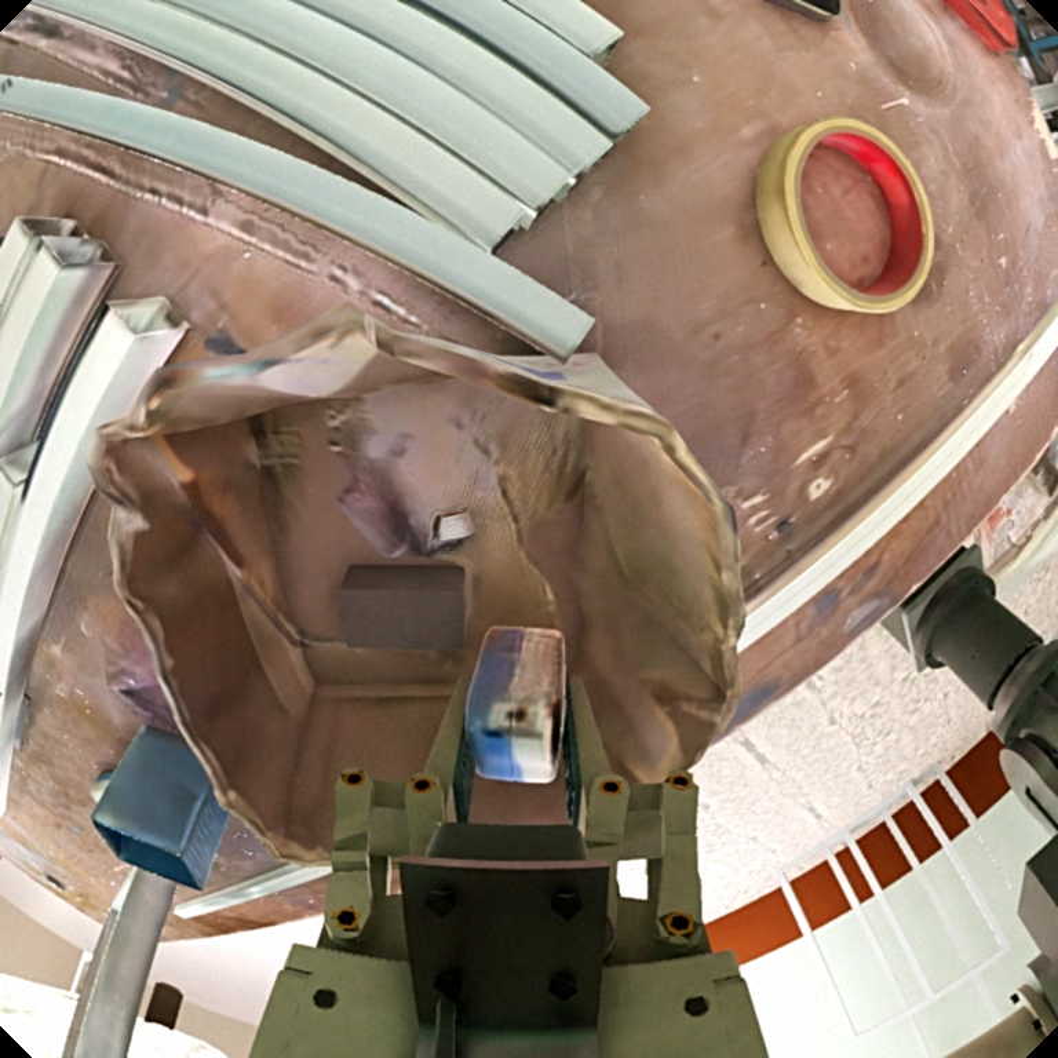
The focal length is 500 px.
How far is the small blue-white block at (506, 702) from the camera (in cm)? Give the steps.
True size: about 2.9 cm
Endpoints: (467, 699), (564, 708)
Apparent size = sqrt((564 - 467)^2 + (708 - 699)^2) = 97 px
Distance = focal length * true size / apparent size = 500 * 2.9 / 97 = 14.9 cm
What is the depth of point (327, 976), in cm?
5.6
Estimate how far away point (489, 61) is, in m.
0.111
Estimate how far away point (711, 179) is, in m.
0.166
